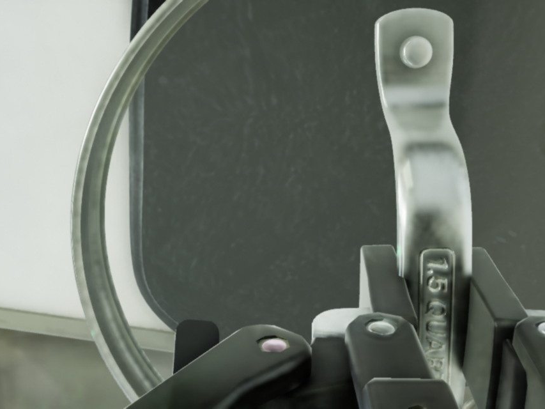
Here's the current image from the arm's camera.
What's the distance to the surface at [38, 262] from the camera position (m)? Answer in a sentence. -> It's about 0.289 m away.
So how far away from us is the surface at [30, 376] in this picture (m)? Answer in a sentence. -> It's 0.330 m away.
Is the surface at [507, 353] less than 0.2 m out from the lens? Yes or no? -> Yes.
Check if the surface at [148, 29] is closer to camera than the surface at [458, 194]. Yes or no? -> No.
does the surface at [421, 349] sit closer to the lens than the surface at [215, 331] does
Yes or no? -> Yes.
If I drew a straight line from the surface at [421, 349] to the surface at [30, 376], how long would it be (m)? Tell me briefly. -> Roughly 0.253 m in a straight line.
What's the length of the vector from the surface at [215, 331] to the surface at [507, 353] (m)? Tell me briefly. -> Best guess: 0.054 m.
